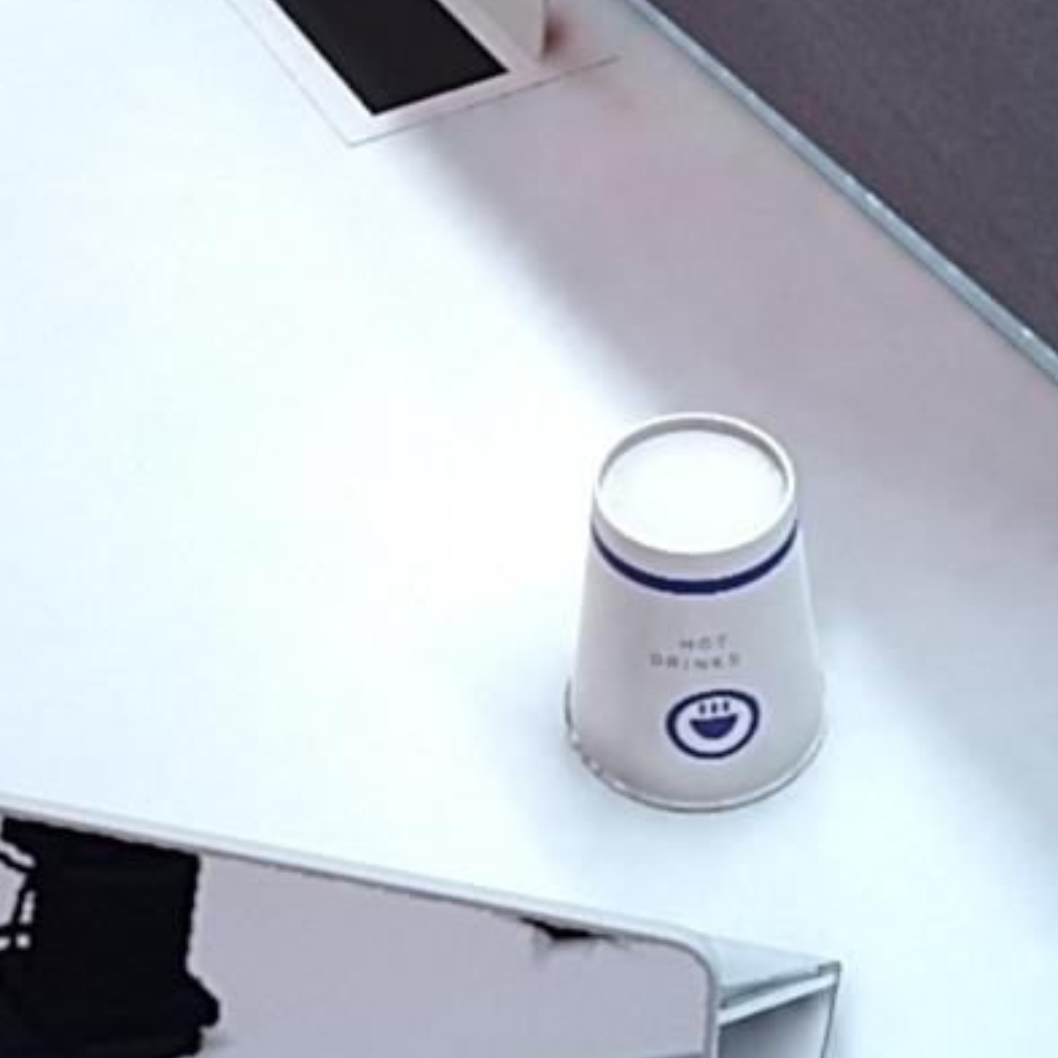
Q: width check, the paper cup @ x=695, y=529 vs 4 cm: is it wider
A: Yes
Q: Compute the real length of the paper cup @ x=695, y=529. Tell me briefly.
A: The physical length of the paper cup @ x=695, y=529 comes to roughly 10.9 cm.
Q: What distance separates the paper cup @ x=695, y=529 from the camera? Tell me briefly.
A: The camera is separated from the paper cup @ x=695, y=529 by 54.4 cm.
